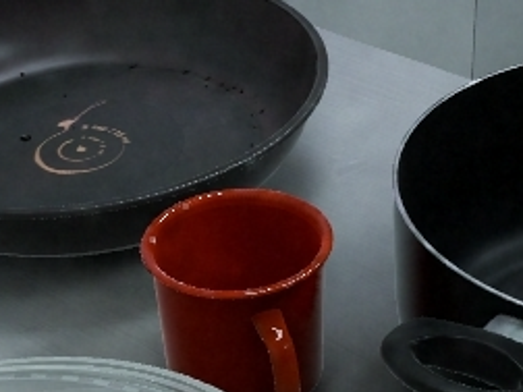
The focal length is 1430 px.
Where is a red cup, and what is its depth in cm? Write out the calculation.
Pixel: (235, 281)
Edge pixels: (155, 294), (323, 308)
Size in the image = sqrt((323 - 155)^2 + (308 - 294)^2) = 169 px
Physical size ≈ 8.1 cm
Depth = focal length * physical size / size in the image = 1430 * 8.1 / 169 = 68.5 cm
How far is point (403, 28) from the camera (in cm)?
223.0
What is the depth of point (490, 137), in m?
0.75
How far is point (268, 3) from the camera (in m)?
0.93
